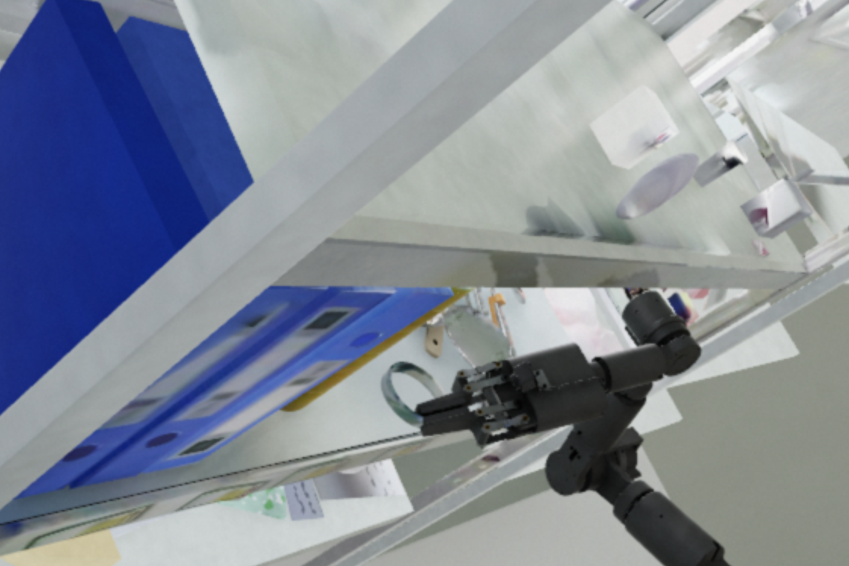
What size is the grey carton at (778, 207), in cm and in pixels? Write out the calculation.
Physical span: about 8.3 cm
Opposite edges: (752, 225), (801, 193)
Span in pixels = sqrt((801 - 752)^2 + (225 - 193)^2) = 59 px
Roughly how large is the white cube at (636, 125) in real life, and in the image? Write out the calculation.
Physical span: about 7.5 cm
Opposite edges: (603, 149), (664, 106)
Span in pixels = sqrt((664 - 603)^2 + (149 - 106)^2) = 75 px
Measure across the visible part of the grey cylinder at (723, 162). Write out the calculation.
Physical span: about 6.9 cm
Opposite edges: (699, 184), (741, 147)
Span in pixels = sqrt((741 - 699)^2 + (184 - 147)^2) = 56 px
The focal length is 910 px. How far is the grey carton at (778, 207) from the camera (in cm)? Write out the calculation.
Distance = focal length * physical span / span in pixels = 910 * 8.3 / 59 = 128.0 cm
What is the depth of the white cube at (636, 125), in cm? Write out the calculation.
Distance = focal length * physical span / span in pixels = 910 * 7.5 / 75 = 91.0 cm
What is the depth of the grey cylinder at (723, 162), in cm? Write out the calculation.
Distance = focal length * physical span / span in pixels = 910 * 6.9 / 56 = 112.1 cm
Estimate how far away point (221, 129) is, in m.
0.64
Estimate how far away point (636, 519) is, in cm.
124.6
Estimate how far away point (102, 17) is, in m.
0.60
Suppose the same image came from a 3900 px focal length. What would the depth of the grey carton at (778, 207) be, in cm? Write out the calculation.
Distance = focal length * physical span / span in pixels = 3900 * 8.3 / 59 = 548.6 cm
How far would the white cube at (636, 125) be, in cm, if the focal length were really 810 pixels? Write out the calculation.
Distance = focal length * physical span / span in pixels = 810 * 7.5 / 75 = 81.0 cm
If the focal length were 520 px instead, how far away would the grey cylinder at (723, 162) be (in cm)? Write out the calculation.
Distance = focal length * physical span / span in pixels = 520 * 6.9 / 56 = 64.1 cm
